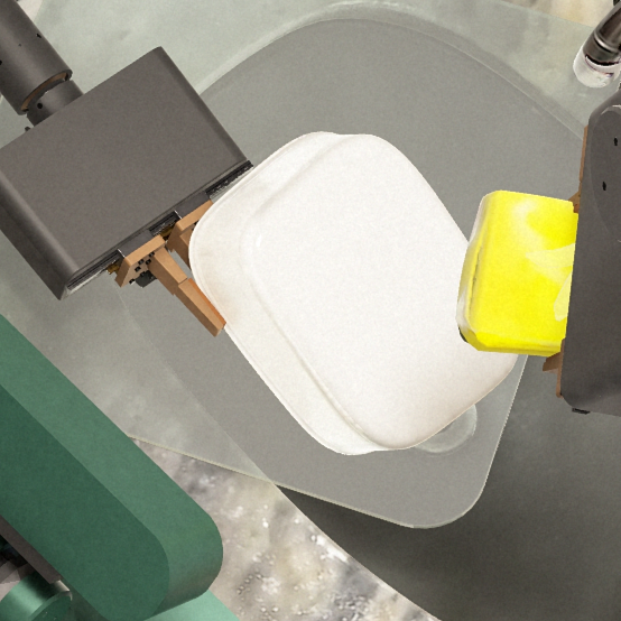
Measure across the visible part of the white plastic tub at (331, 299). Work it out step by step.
Physical size ≈ 18.9 cm
Edges: (258, 166), (450, 422)
Size in the image = √((450 − 258)² + (422 − 166)²) = 320 px
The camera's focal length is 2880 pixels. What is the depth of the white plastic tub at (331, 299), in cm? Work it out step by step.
Depth = focal length × physical size ÷ size in the image = 2880 × 18.9 ÷ 320 = 170.1 cm
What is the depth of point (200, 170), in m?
1.712
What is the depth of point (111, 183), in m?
1.699
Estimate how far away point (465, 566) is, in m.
1.868
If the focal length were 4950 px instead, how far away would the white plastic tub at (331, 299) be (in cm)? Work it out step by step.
Depth = focal length × physical size ÷ size in the image = 4950 × 18.9 ÷ 320 = 292.4 cm
